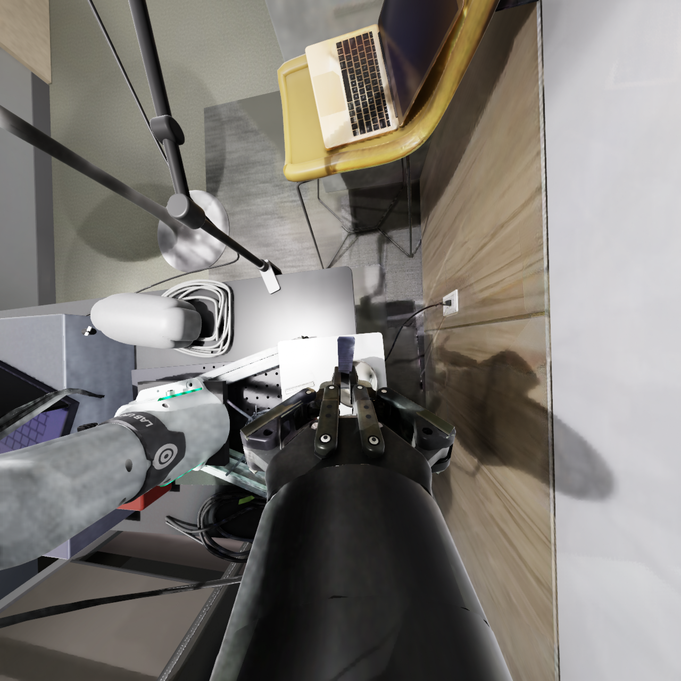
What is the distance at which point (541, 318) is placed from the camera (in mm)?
387

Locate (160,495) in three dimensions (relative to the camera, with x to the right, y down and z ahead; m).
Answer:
(-0.403, 0.347, 0.450)

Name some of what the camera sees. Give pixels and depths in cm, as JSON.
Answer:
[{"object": "laptop", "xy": [367, 73], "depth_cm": 55.9}, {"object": "white cable coil", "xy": [184, 287], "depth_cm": 48.3}, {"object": "white rounded block", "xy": [147, 314], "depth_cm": 38.8}, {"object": "yellow chair", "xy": [461, 46], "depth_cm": 38.0}]

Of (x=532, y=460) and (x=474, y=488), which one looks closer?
(x=532, y=460)

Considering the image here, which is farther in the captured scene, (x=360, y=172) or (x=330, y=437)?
(x=360, y=172)

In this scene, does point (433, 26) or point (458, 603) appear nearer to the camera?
point (458, 603)

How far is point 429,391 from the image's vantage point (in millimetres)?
1168

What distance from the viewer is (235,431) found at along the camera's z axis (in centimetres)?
45.6

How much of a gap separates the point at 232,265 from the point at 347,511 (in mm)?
1709

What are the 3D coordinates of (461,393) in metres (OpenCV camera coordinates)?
(0.450, 0.197, 0.747)

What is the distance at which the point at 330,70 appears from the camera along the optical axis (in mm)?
569

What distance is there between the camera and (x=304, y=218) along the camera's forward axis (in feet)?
4.501

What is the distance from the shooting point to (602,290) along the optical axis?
0.283 metres

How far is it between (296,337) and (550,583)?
0.691m

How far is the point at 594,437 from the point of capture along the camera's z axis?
0.981ft

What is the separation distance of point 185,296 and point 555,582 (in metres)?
0.962

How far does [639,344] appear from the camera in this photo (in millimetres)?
246

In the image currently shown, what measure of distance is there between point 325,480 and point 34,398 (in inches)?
23.89
